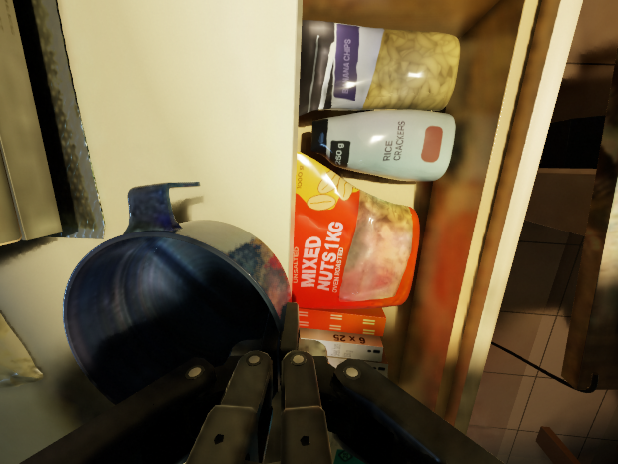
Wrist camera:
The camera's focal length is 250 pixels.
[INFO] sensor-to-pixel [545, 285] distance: 119.4 centimetres.
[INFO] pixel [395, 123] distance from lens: 31.2 centimetres.
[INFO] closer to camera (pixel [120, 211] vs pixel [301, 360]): Pixel [301, 360].
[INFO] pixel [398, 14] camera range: 30.7 centimetres.
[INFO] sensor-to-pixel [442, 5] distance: 28.8 centimetres.
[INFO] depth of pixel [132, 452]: 6.7 centimetres.
